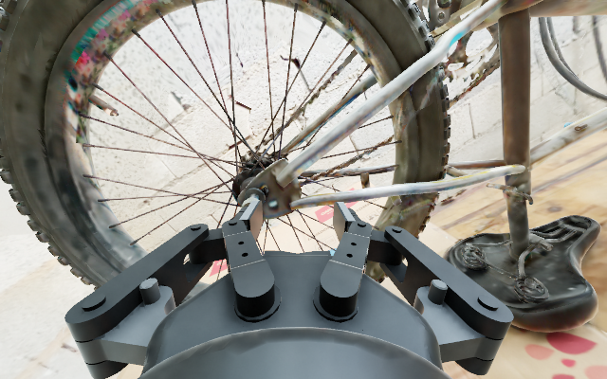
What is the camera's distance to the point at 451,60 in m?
0.274

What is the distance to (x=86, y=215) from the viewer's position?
217mm

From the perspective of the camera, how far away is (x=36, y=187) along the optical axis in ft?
0.628

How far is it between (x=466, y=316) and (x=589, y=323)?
46.8 centimetres

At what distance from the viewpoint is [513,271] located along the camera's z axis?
36.7cm

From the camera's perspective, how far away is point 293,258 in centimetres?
8.3

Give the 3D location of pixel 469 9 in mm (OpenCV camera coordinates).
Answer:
(187, -203, 212)

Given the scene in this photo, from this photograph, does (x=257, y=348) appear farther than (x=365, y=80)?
No

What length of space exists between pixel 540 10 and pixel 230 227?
41.5 cm

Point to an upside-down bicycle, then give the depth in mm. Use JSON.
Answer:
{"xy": [67, 192], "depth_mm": 203}

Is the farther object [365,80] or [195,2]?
[365,80]

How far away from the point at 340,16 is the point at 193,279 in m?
0.253

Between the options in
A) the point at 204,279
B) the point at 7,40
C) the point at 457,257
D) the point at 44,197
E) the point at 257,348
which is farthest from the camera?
the point at 204,279

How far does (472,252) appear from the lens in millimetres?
376

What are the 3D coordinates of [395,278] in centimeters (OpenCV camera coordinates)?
(4.8, 4.7, 9.9)

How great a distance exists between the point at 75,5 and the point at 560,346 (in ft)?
2.303

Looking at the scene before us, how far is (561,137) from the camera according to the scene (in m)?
0.284

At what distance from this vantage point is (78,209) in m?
0.211
